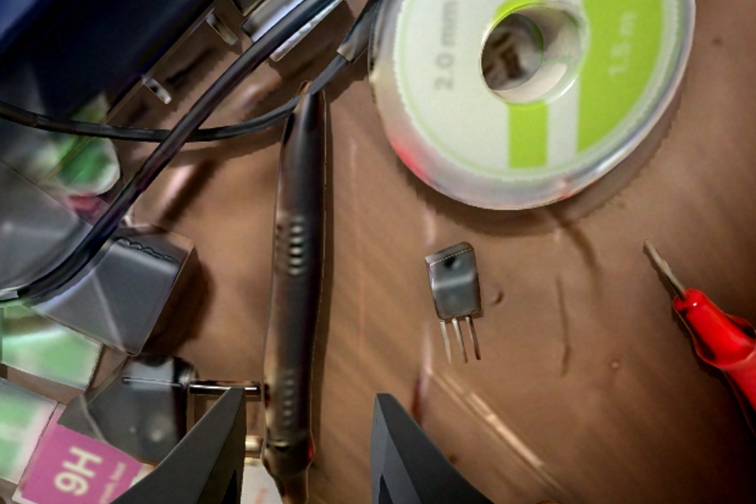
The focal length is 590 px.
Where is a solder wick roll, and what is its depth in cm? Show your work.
Pixel: (586, 29)
Edge pixels: (367, 54), (690, 54)
Size in the image = 690 - 367 = 323 px
True size ≈ 6.1 cm
Distance from the camera = focal length · true size / size in the image = 590 · 6.1 / 323 = 11.1 cm
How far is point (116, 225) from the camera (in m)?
0.124
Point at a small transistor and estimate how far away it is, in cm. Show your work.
Pixel: (463, 294)
Edge pixels: (433, 306), (481, 298)
Size in the image = √((481 - 433)² + (306 - 298)²) = 49 px
True size ≈ 1.1 cm
Distance from the camera = focal length · true size / size in the image = 590 · 1.1 / 49 = 13.2 cm
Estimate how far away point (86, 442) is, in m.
0.161
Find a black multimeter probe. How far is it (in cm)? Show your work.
Pixel: (297, 304)
Edge pixels: (267, 309), (319, 312)
Size in the image = √((319 - 267)² + (312 - 309)²) = 52 px
True size ≈ 1.2 cm
Distance from the camera = focal length · true size / size in the image = 590 · 1.2 / 52 = 13.6 cm
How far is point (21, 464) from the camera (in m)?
0.164
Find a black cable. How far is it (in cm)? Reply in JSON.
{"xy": [148, 172], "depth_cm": 12.1}
